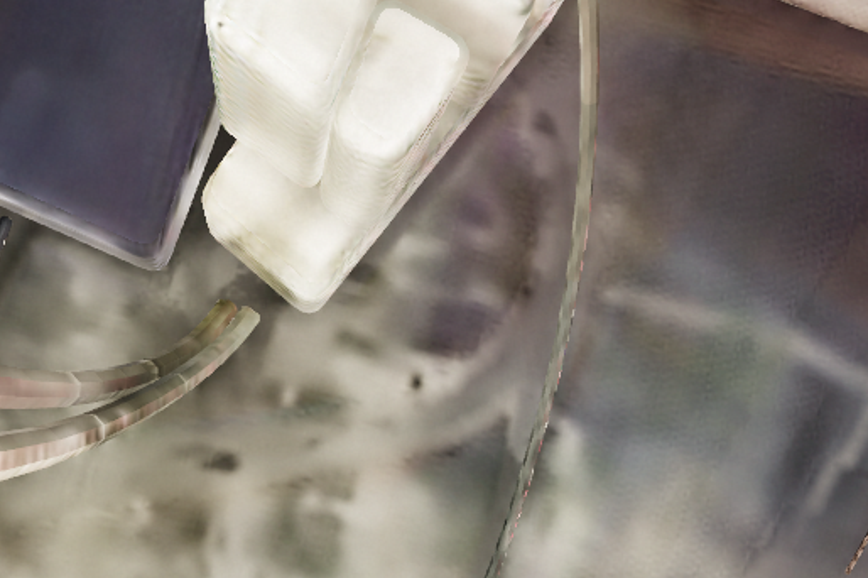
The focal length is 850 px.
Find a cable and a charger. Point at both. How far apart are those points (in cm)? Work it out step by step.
Cable: at (588, 109), depth ~ 16.2 cm
Charger: at (274, 70), depth ~ 15.9 cm
Offset across the image ~ 6.0 cm
Depth offset = 16.2 - 15.9 = 0.3 cm
Total distance = sqrt(offset across the image**2 + depth offset**2) = sqrt(6.0**2 + 0.3**2) = 6.0 cm
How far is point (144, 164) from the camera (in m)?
0.213
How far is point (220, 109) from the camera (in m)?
0.197
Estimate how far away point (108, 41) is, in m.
0.214
